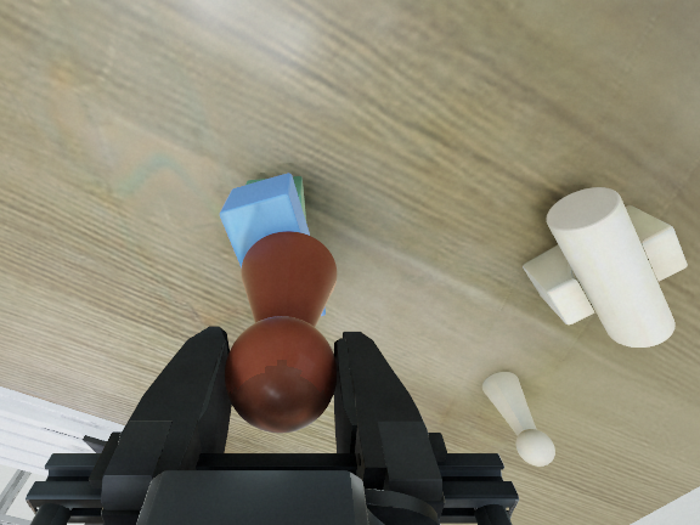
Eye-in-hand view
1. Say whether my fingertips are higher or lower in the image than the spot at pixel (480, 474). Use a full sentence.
The fingertips are higher in the image.
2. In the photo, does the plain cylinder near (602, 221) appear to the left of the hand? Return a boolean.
false
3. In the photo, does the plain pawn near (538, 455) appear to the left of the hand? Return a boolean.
false
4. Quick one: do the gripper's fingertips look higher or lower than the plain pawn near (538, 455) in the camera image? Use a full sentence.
In the camera image, the gripper's fingertips appear higher than the plain pawn near (538, 455).
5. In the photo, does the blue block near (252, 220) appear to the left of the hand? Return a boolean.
true
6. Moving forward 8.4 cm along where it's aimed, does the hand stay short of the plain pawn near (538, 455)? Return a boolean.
false
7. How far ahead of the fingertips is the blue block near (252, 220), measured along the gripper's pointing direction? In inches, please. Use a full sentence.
Counting only the direction the gripper points, the blue block near (252, 220) is ahead of the jaw tips by 1.9 in.
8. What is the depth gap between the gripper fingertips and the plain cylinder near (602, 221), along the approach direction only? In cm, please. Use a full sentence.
To be level with the plain cylinder near (602, 221), the gripper must still advance 6.1 cm.
